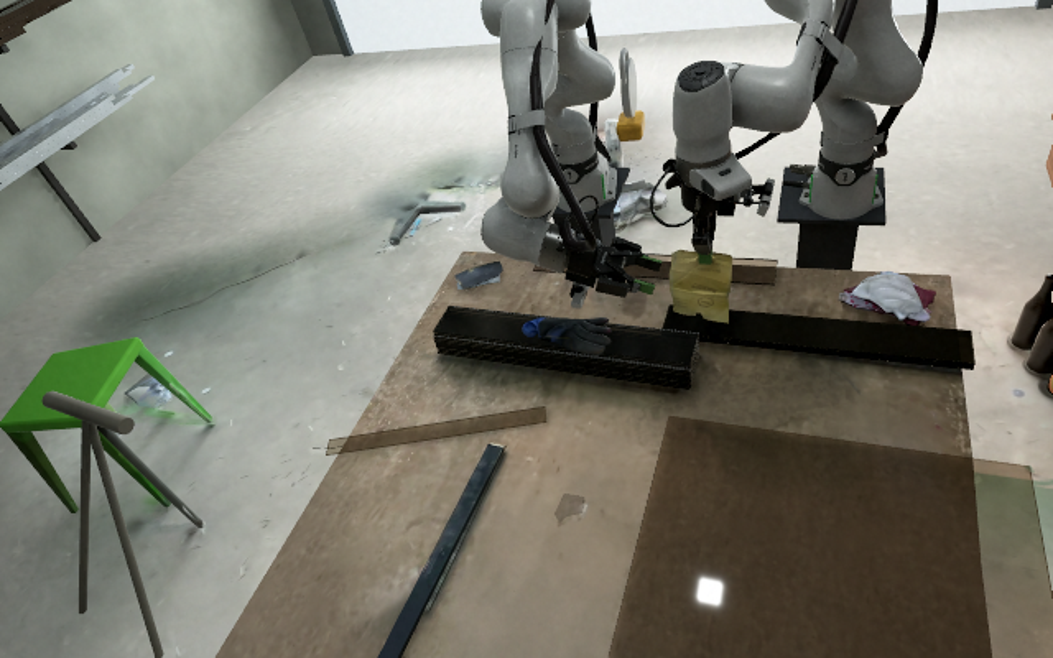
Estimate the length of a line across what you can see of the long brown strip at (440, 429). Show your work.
Real span ≈ 46.8 cm
Opposite edges: (327, 447), (545, 414)
Span in the image = sqrt((545 - 327)^2 + (447 - 414)^2) = 220 px
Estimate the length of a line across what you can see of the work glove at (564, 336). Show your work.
Real span ≈ 17.7 cm
Opposite edges: (526, 336), (607, 336)
Span in the image = 607 - 526 = 81 px
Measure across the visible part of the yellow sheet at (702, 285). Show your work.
Real span ≈ 11.3 cm
Opposite edges: (669, 283), (730, 288)
Span in the image = sqrt((730 - 669)^2 + (288 - 283)^2) = 61 px
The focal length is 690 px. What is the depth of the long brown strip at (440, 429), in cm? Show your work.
Distance = focal length * real span / span in the image = 690 * 46.8 / 220 = 146.8 cm
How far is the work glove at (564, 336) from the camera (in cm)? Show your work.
Distance = focal length * real span / span in the image = 690 * 17.7 / 81 = 150.8 cm
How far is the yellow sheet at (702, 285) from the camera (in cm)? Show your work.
Distance = focal length * real span / span in the image = 690 * 11.3 / 61 = 127.8 cm
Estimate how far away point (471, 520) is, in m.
1.27
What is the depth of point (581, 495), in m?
1.26
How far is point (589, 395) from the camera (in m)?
1.43
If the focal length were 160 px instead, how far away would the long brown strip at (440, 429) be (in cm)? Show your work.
Distance = focal length * real span / span in the image = 160 * 46.8 / 220 = 34.0 cm
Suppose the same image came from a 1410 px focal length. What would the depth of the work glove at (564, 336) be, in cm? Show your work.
Distance = focal length * real span / span in the image = 1410 * 17.7 / 81 = 308.1 cm
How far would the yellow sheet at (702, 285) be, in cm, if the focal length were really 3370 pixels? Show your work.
Distance = focal length * real span / span in the image = 3370 * 11.3 / 61 = 624.3 cm
